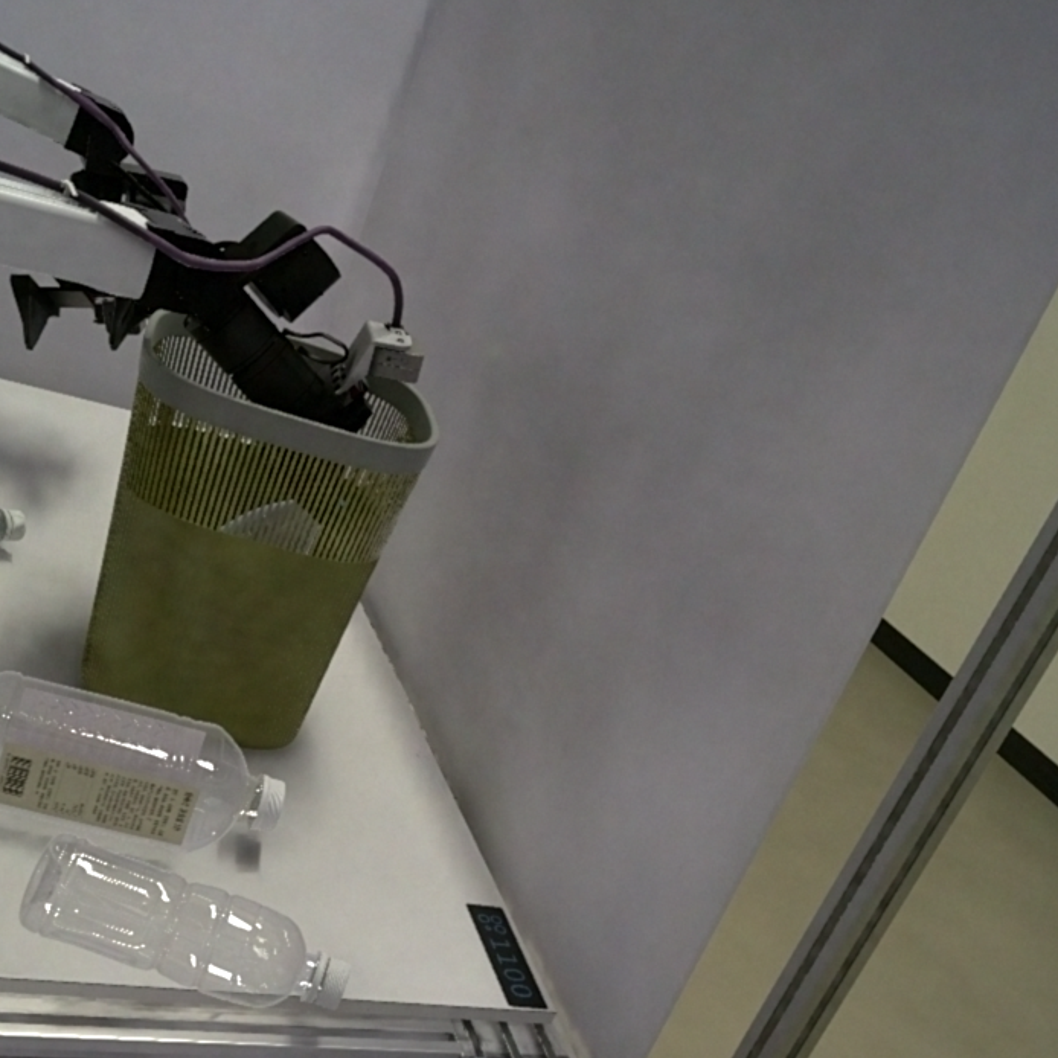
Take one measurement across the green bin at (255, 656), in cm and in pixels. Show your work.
Physical size ≈ 21.6 cm
Endpoints: (114, 500), (368, 579)
Size in pixels = sqrt((368 - 114)^2 + (579 - 500)^2) = 266 px
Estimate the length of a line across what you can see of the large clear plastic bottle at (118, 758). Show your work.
Physical size ≈ 9.7 cm
Endpoints: (100, 833), (133, 703)
Size in pixels = sqrt((133 - 100)^2 + (833 - 703)^2) = 134 px
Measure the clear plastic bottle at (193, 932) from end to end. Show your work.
Physical size ≈ 19.6 cm
Endpoints: (30, 875), (324, 978)
Size in pixels = sqrt((324 - 30)^2 + (978 - 875)^2) = 312 px
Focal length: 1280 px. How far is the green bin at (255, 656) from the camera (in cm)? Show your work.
Depth = focal length * physical size / size in pixels = 1280 * 21.6 / 266 = 103.9 cm
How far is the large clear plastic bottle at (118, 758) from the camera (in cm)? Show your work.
Depth = focal length * physical size / size in pixels = 1280 * 9.7 / 134 = 92.7 cm
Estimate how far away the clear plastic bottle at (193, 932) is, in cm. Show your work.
Depth = focal length * physical size / size in pixels = 1280 * 19.6 / 312 = 80.4 cm
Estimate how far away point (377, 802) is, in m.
1.113
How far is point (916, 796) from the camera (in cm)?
76.4
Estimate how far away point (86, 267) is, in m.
0.903
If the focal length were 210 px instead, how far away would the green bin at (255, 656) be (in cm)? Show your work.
Depth = focal length * physical size / size in pixels = 210 * 21.6 / 266 = 17.1 cm
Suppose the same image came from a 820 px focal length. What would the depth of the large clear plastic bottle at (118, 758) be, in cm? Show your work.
Depth = focal length * physical size / size in pixels = 820 * 9.7 / 134 = 59.4 cm
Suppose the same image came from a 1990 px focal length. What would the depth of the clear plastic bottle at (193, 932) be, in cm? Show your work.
Depth = focal length * physical size / size in pixels = 1990 * 19.6 / 312 = 125.0 cm
